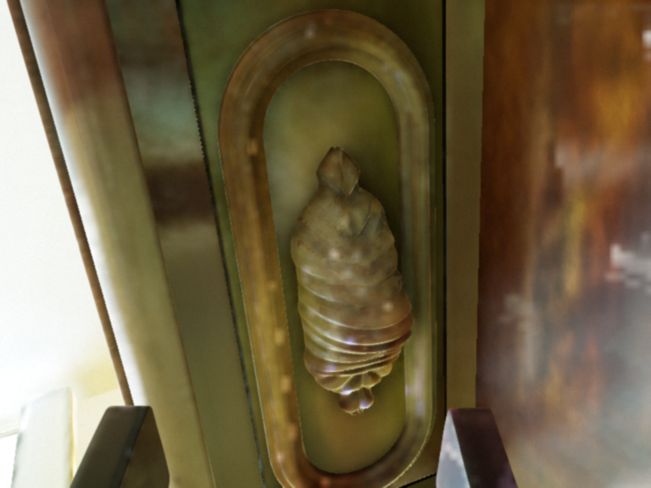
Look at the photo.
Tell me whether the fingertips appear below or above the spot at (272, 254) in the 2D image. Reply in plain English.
In the 2D image, the fingertips are below the spot at (272, 254).
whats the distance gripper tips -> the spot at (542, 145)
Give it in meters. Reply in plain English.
I estimate 0.101 meters.
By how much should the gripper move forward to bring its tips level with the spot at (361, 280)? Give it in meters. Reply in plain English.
I'd say 0.058 meters.
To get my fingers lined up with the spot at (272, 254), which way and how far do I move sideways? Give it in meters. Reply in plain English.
It's 0.011 meters left.
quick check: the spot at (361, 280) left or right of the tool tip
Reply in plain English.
Right for the spot at (361, 280).
